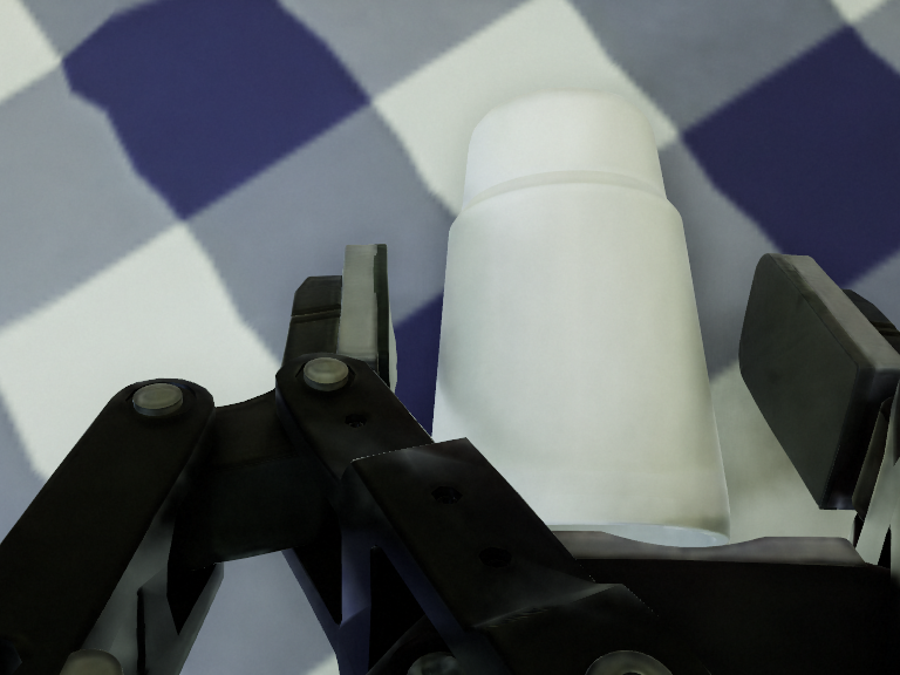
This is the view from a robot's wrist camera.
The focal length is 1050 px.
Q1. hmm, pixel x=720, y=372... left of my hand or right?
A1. right

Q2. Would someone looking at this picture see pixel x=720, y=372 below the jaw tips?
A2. yes

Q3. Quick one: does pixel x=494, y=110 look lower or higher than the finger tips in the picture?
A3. higher

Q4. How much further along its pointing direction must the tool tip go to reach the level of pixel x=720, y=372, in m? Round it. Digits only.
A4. 0.01

